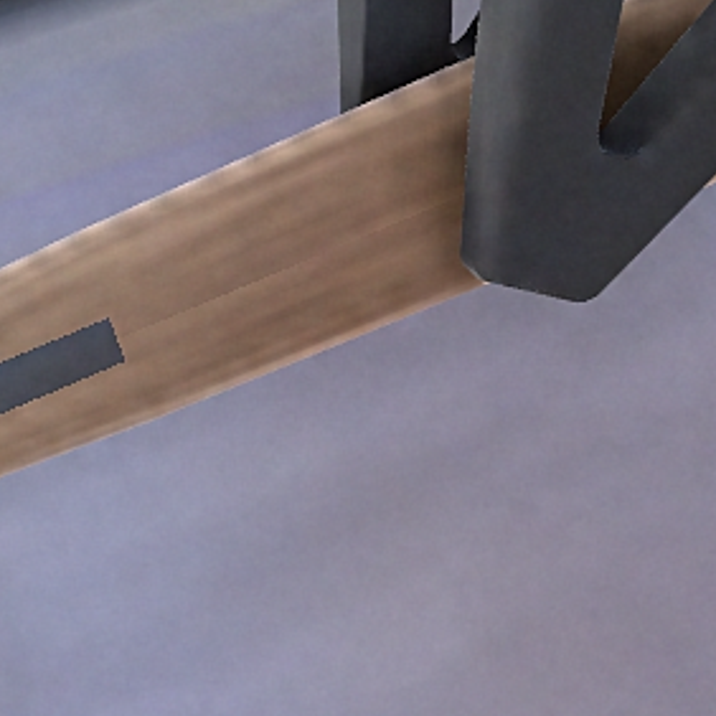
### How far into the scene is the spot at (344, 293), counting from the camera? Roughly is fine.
Looks like 34 cm.

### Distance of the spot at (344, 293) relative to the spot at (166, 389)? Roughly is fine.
Looks like 2 cm.

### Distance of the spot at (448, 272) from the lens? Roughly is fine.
It's 35 cm away.

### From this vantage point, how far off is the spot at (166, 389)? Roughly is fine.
34 cm.

